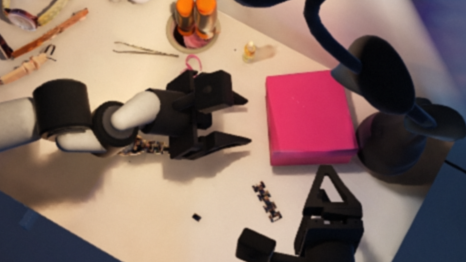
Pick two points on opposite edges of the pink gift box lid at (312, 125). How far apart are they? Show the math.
Actual size ~ 11.1 cm
Edges: (308, 72), (315, 156)
Size in pixels = sqrt((315 - 308)**2 + (156 - 72)**2) = 84 px
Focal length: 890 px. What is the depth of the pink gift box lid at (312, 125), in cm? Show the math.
Distance = focal length * actual size / size in pixels = 890 * 11.1 / 84 = 117.6 cm
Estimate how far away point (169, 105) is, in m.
1.090
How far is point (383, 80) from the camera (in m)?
0.898
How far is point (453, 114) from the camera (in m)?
0.993
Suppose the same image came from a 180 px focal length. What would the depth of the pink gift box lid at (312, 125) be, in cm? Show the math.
Distance = focal length * actual size / size in pixels = 180 * 11.1 / 84 = 23.8 cm
